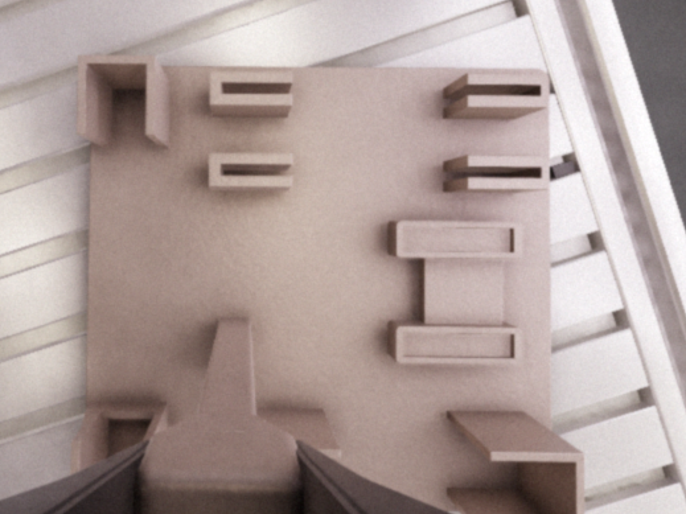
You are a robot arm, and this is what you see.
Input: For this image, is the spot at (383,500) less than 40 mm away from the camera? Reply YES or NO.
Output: NO
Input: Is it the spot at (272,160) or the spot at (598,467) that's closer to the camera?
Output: The spot at (272,160)
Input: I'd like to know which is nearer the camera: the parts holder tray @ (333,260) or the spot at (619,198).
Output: The parts holder tray @ (333,260)
